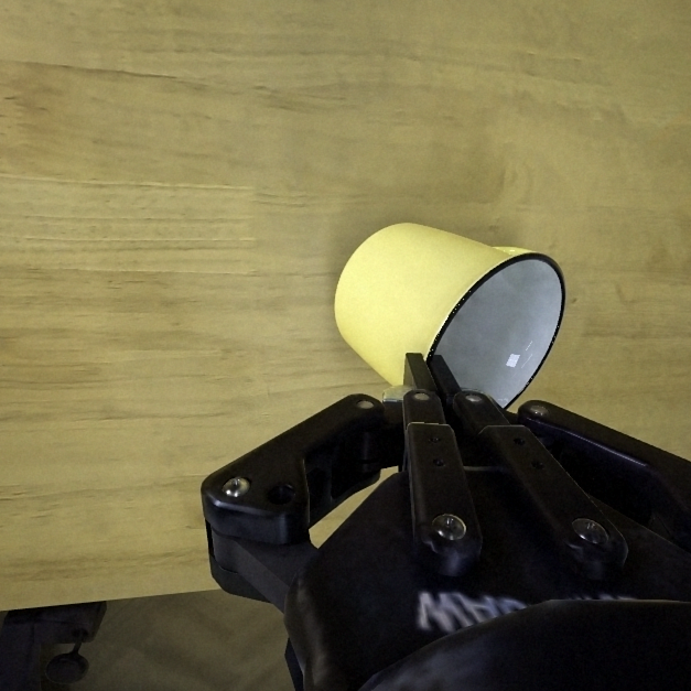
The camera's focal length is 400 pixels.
<question>is the yellow mug @ (x=476, y=314) closer than 10 cm to the camera</question>
<answer>No.</answer>
<question>How much distance separates the camera from point (x=526, y=320)?</question>
<answer>It's roughly 21.7 cm from the lens.</answer>
<question>Camera-to-point (x=22, y=219) range?</question>
<answer>Depth: 22.0 cm.</answer>
<question>Point (x=149, y=544) to the yellow mug @ (x=476, y=314), how far?</question>
<answer>About 30.0 cm.</answer>
<question>What's the camera's distance to point (x=212, y=650)?</question>
<answer>I'd say 136.9 cm.</answer>
<question>Distance from camera: which is greater, point (x=255, y=36) or point (x=32, y=540)?</question>
<answer>The farther one is point (x=32, y=540).</answer>
<question>Where along the depth axis is point (x=149, y=544), counting from the camera?</question>
<answer>It's 31.4 cm away.</answer>
